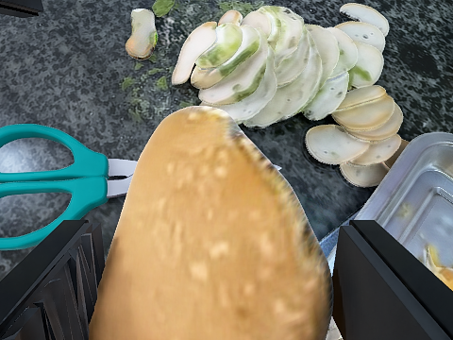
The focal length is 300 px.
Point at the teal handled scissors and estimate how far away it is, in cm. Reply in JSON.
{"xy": [98, 191], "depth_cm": 21.4}
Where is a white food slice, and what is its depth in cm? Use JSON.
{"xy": [371, 13], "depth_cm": 30.6}
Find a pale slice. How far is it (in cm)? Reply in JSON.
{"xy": [253, 73], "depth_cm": 23.8}
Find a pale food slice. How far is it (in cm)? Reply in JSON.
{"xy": [326, 36], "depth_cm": 26.1}
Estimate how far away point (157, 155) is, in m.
0.092
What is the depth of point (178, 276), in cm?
6.9
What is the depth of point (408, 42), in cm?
30.0
